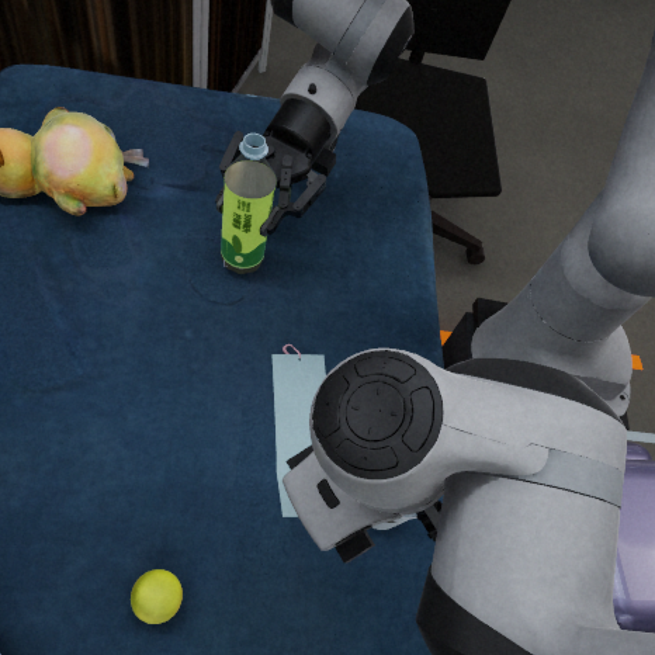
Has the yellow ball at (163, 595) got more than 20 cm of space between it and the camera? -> Yes
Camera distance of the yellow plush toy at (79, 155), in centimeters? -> 79.5 cm
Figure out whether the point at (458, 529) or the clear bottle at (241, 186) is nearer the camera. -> The point at (458, 529)
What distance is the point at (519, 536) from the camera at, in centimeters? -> 31.6 cm
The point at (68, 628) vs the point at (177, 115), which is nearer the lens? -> The point at (68, 628)
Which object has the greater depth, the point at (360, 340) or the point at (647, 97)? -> The point at (360, 340)
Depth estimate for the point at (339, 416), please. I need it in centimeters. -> 32.5 cm
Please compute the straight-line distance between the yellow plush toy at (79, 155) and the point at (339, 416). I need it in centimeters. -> 63.5 cm
